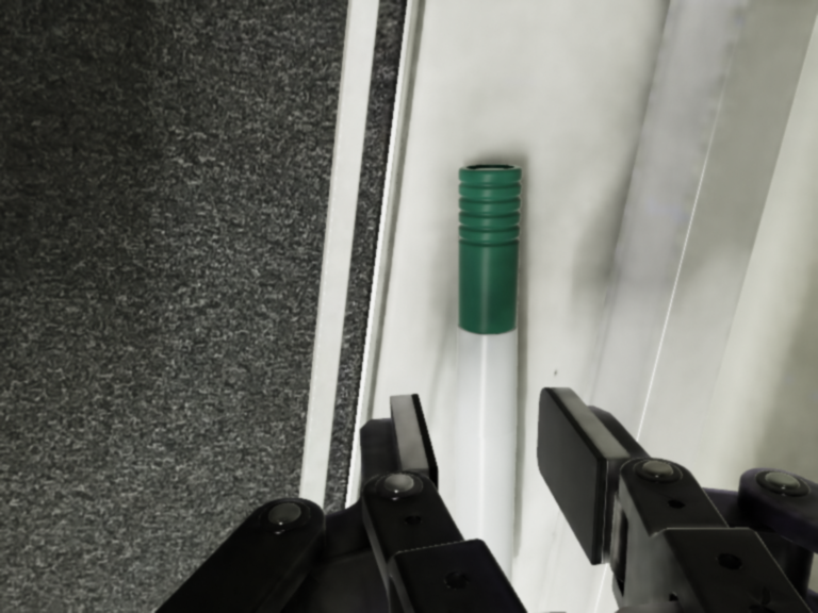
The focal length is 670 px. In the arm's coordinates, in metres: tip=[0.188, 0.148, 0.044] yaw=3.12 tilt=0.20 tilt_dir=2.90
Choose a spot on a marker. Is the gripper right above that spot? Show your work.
Marker: pixel (483, 483)
Where the gripper would land: (429, 370)
Gap right in the image ≈ 0.011 m
Gap up in the image ≈ -0.029 m
Image right, in the arm's axes = (cos(yaw), sin(yaw)) = (cos(3.12), sin(3.12)) = (-1.000, 0.022)
Image up, in the arm's axes = (-sin(yaw), cos(yaw)) = (-0.022, -1.000)
Move = gap right × image right + gap up × image up = 0.011 × (-1.000, 0.022) + (-0.029) × (-0.022, -1.000) = (-0.010, 0.029) m
New position = tip + move = (0.188, 0.148) + (-0.010, 0.029) = (0.178, 0.177) m
Length of the move = √((-0.010)² + 0.029²) = 0.031 m
Lined up (within 0.02 m)? 0.031 ≥ 0.02, so no
